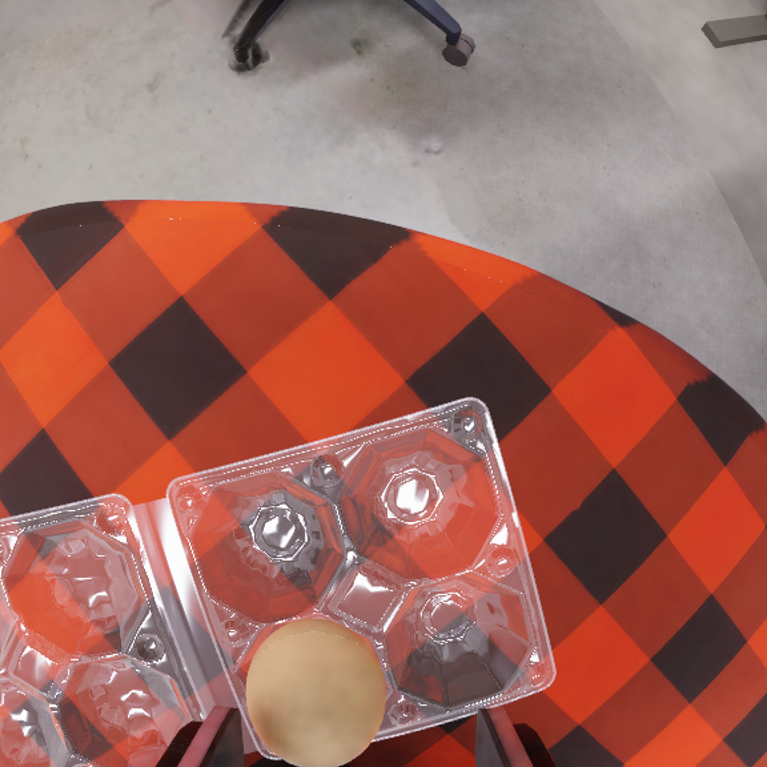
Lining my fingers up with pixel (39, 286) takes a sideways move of 13.7 cm to the left.
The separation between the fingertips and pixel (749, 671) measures 19.7 cm.
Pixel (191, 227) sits 18.5 cm from the gripper's fingertips.
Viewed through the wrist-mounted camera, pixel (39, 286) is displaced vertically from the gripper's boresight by 14.0 cm up.
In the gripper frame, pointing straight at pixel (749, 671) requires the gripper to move down.
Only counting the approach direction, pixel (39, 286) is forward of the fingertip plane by 5.6 cm.
